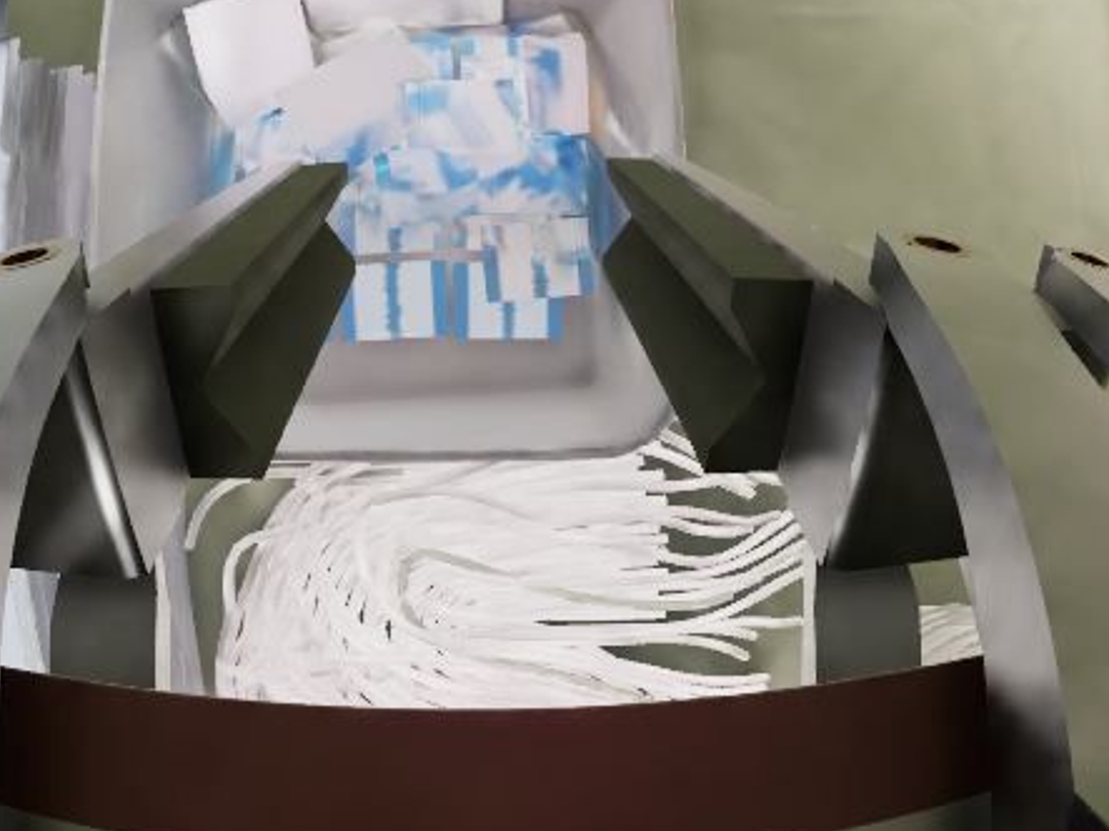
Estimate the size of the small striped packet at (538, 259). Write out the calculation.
True span ≈ 3.1 cm
Edges: (483, 264), (590, 255)
Span in the image = √((590 - 483)² + (264 - 255)²) = 107 px
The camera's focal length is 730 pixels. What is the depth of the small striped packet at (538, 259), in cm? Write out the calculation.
Depth = focal length · true span / span in the image = 730 · 3.1 / 107 = 21.1 cm
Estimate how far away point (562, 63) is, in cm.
19.4
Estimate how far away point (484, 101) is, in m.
0.193
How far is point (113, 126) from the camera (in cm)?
15.2
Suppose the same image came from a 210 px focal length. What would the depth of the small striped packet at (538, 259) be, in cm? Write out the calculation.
Depth = focal length · true span / span in the image = 210 · 3.1 / 107 = 6.1 cm
